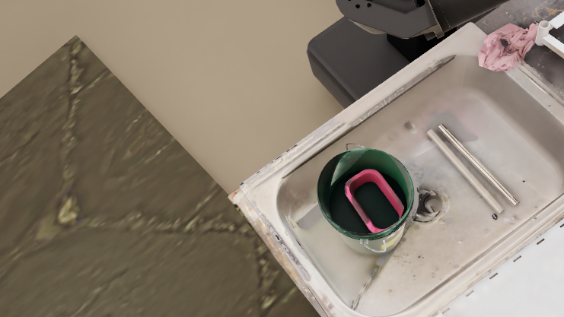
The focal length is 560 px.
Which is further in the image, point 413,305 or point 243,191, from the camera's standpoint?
point 243,191

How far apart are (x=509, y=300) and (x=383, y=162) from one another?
0.32 m

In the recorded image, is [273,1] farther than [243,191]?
Yes

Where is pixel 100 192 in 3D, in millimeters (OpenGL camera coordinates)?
(-667, -126, -2071)

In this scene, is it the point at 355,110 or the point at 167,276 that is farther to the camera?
the point at 167,276

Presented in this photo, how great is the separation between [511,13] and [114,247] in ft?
4.80

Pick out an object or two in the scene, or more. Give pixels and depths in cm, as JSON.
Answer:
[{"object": "pink crumpled cloth", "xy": [508, 41], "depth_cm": 115.0}, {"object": "metallic pole", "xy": [457, 142], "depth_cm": 122.8}, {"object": "pink container", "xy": [352, 185], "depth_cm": 109.2}]

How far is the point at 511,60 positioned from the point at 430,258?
1.422 feet

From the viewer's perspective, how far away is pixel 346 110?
117.2 centimetres

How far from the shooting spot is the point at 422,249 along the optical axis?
1.17m

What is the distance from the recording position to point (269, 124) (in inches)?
81.18

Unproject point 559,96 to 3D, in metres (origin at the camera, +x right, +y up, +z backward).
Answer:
(0.539, 0.121, -1.093)

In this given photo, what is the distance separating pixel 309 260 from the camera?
3.470 feet

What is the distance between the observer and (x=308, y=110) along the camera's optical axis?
205.5cm

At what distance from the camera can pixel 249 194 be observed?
1141 mm

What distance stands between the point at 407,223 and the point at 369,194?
5.89 inches

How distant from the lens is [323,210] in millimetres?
1011

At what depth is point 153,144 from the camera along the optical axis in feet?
6.91
